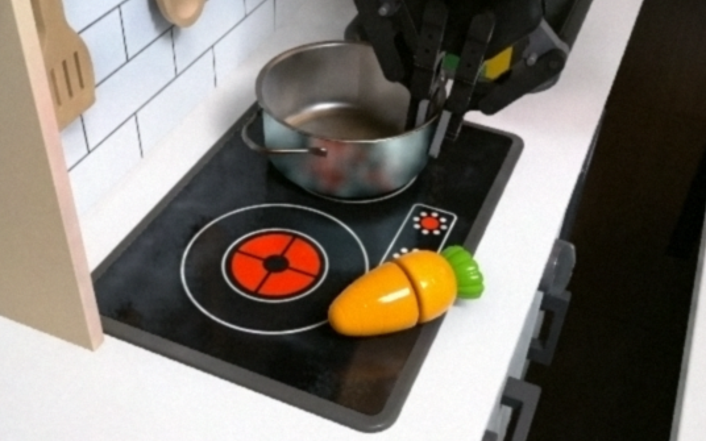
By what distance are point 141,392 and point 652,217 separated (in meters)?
1.166

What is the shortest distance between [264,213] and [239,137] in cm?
8.3

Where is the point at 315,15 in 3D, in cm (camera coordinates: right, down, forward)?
(-3.2, -17.7, 73.4)

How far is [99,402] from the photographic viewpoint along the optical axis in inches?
16.55

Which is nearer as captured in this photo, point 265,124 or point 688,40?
point 265,124

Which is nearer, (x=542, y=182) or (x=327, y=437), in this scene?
(x=327, y=437)

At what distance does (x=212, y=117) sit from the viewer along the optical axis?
2.000ft

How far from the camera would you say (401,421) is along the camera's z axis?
16.51 inches

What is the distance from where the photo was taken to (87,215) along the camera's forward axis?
0.524m

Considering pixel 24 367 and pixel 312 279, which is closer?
pixel 24 367

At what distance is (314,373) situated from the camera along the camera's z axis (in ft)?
1.425

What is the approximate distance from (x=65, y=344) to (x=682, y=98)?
1.533 meters

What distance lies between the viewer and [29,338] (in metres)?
0.448

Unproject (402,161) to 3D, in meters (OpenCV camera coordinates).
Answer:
(0.030, -0.036, 0.519)

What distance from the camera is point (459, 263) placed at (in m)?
0.456

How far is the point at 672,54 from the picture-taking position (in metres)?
1.842

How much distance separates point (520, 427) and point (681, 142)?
1.123 meters
